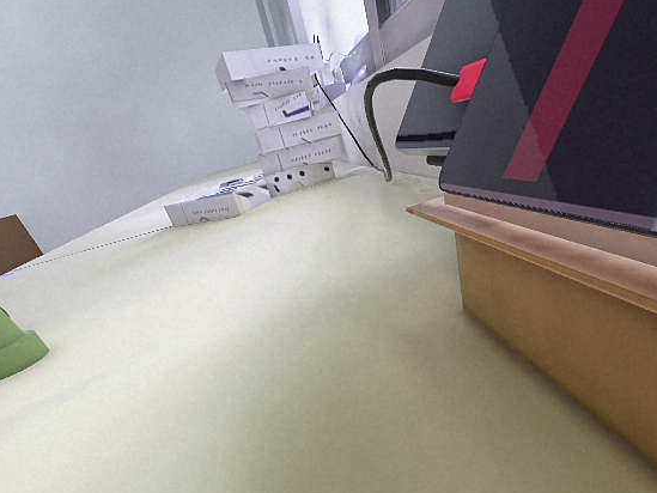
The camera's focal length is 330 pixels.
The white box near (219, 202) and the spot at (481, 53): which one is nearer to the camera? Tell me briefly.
The spot at (481, 53), it seems.
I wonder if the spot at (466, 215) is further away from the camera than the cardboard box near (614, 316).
Yes.
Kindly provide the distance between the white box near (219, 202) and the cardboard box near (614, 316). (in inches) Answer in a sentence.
It's about 19.4 in.
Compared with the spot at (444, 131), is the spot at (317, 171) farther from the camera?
Yes.
